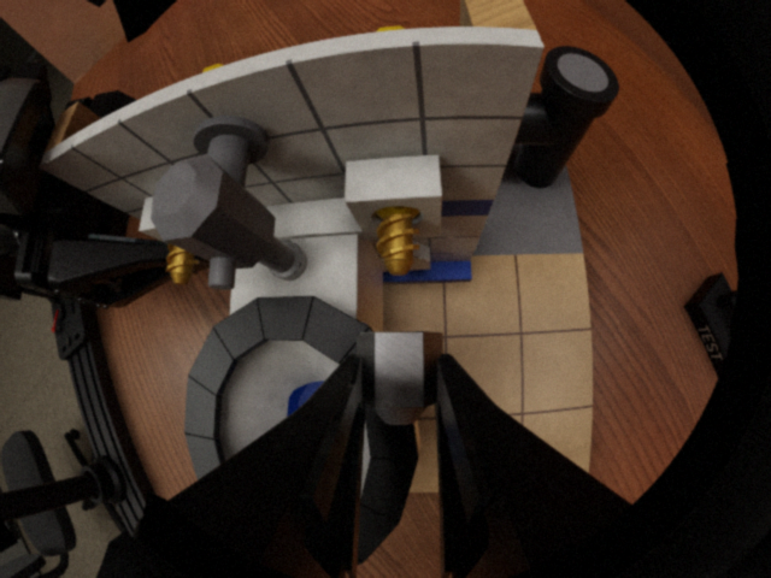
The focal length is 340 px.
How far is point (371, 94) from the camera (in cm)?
7.0
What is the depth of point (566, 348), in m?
0.205
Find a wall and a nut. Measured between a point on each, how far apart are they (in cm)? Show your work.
Wall: at (233, 166), depth ≈ 7.7 cm
Nut: at (410, 366), depth ≈ 8.7 cm
Offset in the image plane ≈ 6.7 cm
Depth offset = 8.7 - 7.7 = 1.0 cm
Straight-line distance = sqrt(offset in the image plane^2 + depth offset^2) = sqrt(6.7^2 + 1.0^2) = 6.8 cm
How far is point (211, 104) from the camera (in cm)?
6.7
